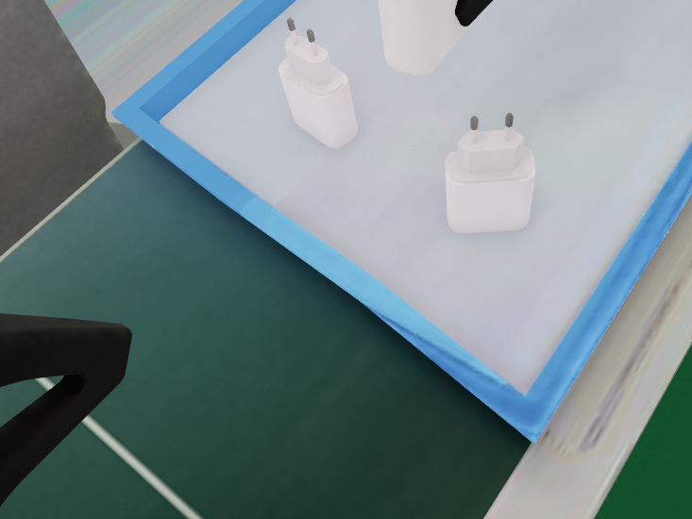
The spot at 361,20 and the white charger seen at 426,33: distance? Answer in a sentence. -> The straight-line distance between the spot at 361,20 and the white charger seen at 426,33 is 0.257 m.
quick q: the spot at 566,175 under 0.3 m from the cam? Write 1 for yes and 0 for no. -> 0
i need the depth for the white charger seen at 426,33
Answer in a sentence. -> In this image, the depth of the white charger seen at 426,33 is roughly 0.272 m.
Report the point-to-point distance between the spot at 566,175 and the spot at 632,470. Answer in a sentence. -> Measured point to point, the spot at 566,175 and the spot at 632,470 are 0.180 m apart.
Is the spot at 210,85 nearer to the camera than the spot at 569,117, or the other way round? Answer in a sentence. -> In the depth comparison of the spot at 569,117 and the spot at 210,85, the closer one is the spot at 569,117.
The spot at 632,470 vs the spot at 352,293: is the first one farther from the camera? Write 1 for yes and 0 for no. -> 0
